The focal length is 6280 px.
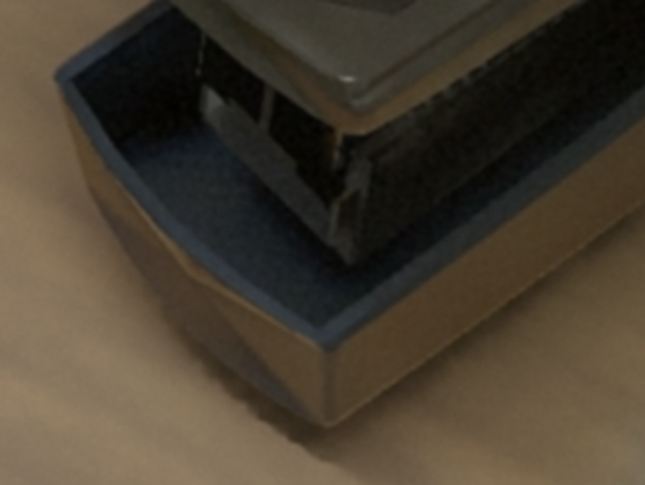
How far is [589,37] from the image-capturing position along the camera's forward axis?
0.467 metres

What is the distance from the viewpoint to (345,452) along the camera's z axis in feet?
1.572

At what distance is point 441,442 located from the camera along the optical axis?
1.573 feet

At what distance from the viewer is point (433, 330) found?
47.0 centimetres

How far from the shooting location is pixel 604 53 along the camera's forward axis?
0.472 m

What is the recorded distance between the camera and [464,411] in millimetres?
481

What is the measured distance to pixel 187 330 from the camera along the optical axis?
48.4 centimetres
